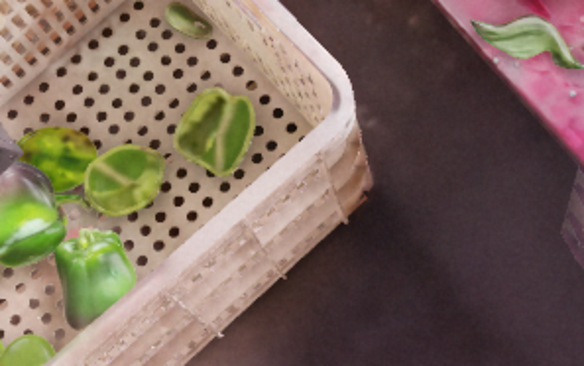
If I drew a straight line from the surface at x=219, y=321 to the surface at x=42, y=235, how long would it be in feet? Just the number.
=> 0.6
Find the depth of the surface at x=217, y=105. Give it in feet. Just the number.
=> 4.5
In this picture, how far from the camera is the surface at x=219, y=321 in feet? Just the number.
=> 4.3
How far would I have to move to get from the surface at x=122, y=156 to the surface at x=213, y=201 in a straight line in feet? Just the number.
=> 0.3
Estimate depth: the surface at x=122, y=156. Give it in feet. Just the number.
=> 4.5
